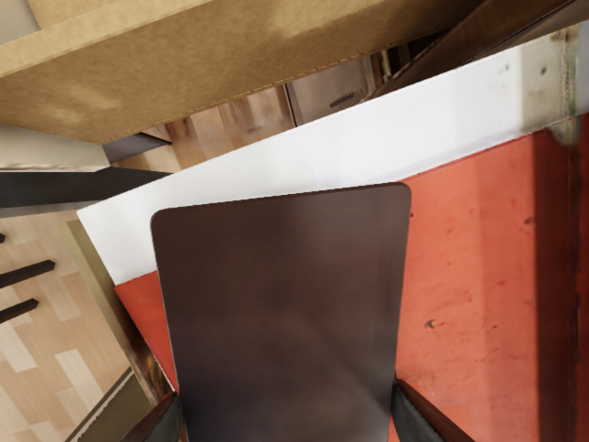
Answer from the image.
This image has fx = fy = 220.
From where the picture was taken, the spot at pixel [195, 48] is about 0.104 metres away.
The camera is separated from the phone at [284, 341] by 0.072 metres.
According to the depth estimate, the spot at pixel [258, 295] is 0.069 metres from the camera.
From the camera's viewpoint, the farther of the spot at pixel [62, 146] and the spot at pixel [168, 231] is the spot at pixel [62, 146].
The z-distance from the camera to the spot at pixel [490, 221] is 0.094 metres.
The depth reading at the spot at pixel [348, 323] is 0.072 metres.
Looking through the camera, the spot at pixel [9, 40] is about 0.129 metres away.
